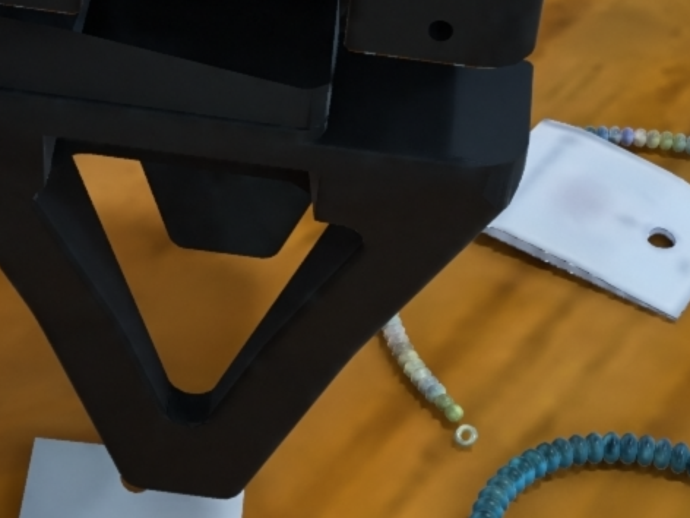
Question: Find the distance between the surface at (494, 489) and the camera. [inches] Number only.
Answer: 16.4

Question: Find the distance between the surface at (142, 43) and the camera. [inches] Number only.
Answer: 12.4

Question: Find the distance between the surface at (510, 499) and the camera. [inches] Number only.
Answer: 16.5

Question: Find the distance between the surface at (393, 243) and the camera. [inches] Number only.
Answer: 13.0

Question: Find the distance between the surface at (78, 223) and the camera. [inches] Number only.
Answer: 13.6

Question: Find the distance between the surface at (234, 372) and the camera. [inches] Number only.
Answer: 14.3

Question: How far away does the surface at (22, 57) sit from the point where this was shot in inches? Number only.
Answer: 12.3

